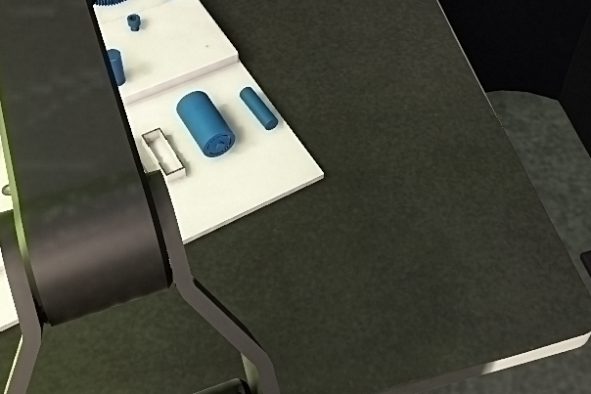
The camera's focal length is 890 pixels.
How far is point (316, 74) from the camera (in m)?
0.926
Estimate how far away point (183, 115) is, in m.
0.834
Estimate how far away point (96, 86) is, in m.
0.300
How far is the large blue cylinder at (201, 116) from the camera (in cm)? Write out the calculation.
Actual span ≈ 6.6 cm
Edges: (186, 94), (225, 153)
Span in pixels = √((225 - 186)² + (153 - 94)²) = 71 px
Distance from the camera = focal length · actual span / span in pixels = 890 · 6.6 / 71 = 82.7 cm
